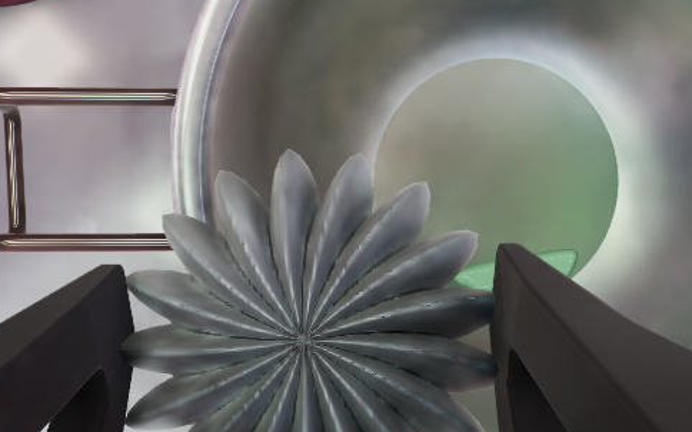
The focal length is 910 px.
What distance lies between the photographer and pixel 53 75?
0.977 ft

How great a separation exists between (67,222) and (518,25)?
158 millimetres

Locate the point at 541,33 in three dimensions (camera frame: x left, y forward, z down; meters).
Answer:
(-0.049, 0.228, -0.045)

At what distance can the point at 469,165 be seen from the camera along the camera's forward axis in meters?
0.23

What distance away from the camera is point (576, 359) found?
80 millimetres

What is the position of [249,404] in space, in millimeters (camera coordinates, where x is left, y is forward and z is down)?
(11, 105, 22)

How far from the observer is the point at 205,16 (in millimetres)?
162

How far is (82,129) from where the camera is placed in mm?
298

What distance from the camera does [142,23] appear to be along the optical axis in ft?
0.98

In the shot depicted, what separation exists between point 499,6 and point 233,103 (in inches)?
3.12

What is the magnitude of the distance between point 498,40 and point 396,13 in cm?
2.8

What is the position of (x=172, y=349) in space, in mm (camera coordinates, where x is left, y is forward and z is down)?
(21, 109, 16)

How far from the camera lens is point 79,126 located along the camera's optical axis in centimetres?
29.8

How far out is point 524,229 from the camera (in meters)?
0.23

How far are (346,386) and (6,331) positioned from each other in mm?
38

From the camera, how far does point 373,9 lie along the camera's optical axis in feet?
0.71
